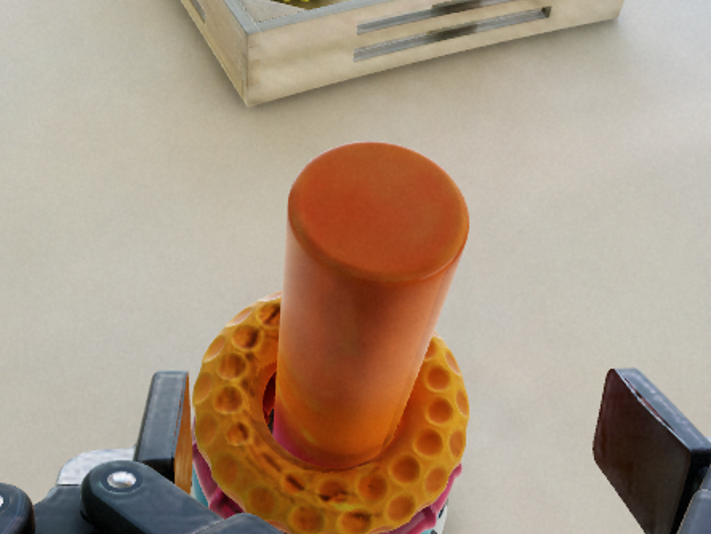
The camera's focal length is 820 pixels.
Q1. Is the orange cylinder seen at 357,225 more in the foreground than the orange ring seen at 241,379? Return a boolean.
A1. true

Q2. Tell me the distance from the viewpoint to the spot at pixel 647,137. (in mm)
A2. The depth is 482 mm.

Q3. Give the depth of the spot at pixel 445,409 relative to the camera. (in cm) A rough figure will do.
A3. Around 25 cm.

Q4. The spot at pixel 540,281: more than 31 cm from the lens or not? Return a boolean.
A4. true

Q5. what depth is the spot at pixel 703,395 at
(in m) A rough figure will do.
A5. That's 0.38 m.

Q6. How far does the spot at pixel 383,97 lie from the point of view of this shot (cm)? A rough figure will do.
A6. Depth: 47 cm.

